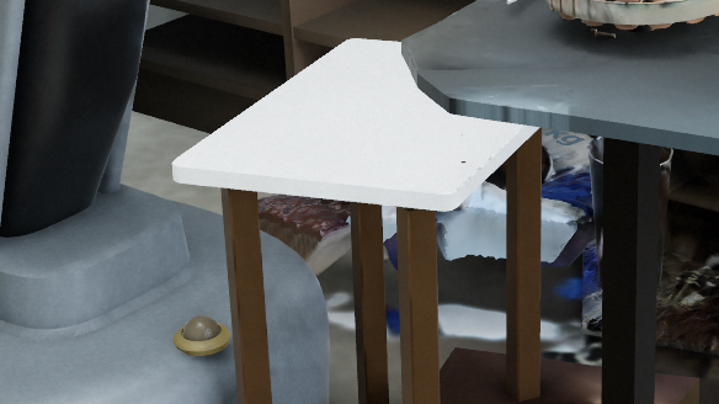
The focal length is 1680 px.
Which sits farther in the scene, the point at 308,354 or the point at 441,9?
the point at 441,9

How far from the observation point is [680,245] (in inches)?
97.85

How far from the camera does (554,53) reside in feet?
4.098

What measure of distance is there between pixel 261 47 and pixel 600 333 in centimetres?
108.2

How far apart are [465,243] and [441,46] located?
1.079 metres

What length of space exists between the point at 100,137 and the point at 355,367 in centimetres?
59.2

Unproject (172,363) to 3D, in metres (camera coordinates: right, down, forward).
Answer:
(-0.199, 0.173, 1.799)

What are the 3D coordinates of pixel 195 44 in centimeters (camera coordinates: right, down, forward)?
(-31.1, -29.7, 318.3)

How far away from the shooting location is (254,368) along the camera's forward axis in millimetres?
1759

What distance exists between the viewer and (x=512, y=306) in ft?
6.230

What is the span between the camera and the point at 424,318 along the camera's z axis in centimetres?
163.0

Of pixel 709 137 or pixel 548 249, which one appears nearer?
pixel 709 137

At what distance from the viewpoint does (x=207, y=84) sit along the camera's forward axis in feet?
9.940

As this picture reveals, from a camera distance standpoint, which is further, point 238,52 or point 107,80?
point 238,52

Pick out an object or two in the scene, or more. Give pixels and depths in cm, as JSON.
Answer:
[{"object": "stool", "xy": [361, 106], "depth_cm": 172.3}]

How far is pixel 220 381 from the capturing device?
1823 mm

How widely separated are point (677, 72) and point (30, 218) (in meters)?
0.921

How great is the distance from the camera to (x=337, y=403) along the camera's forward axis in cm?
221.4
